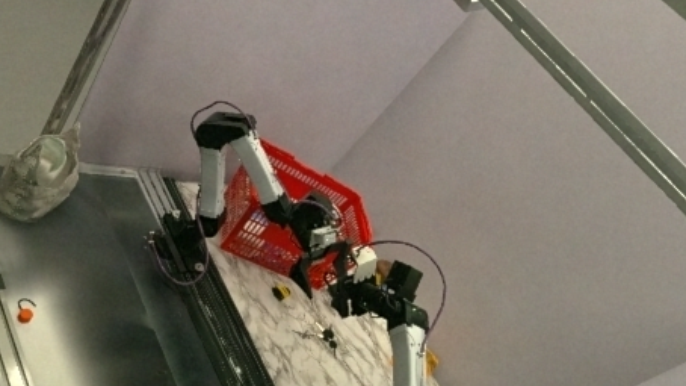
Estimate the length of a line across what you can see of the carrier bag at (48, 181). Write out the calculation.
Physical size ≈ 15.6 cm
Edges: (23, 145), (62, 201)
Apparent size = √((62 − 23)² + (201 − 145)²) = 68 px
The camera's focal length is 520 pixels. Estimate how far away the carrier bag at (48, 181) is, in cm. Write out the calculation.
Distance from the camera = focal length × physical size ÷ apparent size = 520 × 15.6 ÷ 68 = 119.3 cm
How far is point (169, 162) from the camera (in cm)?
161.6
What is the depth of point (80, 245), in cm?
126.4
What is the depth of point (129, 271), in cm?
130.6
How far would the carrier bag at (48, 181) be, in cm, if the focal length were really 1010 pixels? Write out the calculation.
Distance from the camera = focal length × physical size ÷ apparent size = 1010 × 15.6 ÷ 68 = 231.7 cm
